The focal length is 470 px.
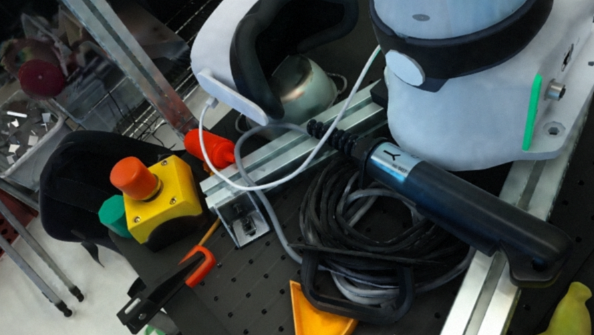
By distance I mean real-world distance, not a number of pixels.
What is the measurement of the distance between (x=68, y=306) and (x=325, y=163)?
1269 millimetres

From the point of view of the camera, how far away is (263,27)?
50.4 cm

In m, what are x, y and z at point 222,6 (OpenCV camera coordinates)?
(-0.083, -0.179, 0.529)

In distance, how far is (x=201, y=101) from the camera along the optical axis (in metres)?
1.78

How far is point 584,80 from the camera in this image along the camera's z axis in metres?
0.41

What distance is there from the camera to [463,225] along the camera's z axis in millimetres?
375

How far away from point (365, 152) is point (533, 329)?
0.20 metres

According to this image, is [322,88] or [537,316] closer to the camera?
[537,316]

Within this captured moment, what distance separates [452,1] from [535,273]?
0.19m

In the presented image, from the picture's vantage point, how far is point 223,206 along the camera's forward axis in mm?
498

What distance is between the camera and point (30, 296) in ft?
5.05

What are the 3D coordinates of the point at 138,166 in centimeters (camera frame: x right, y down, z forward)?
(-16.7, -0.1, 49.8)

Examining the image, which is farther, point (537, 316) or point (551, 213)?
point (551, 213)

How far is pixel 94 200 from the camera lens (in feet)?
4.08

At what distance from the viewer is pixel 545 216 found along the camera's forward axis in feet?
1.26

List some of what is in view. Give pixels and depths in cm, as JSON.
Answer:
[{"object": "headset", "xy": [289, 24], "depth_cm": 57.8}, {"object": "black handheld controller", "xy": [501, 224], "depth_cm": 35.3}, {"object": "yellow banana", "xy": [563, 328], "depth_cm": 35.5}, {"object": "clamp", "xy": [195, 265], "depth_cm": 50.3}, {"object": "emergency stop button", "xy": [176, 198], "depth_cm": 51.7}]

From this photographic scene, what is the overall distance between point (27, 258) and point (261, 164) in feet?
4.76
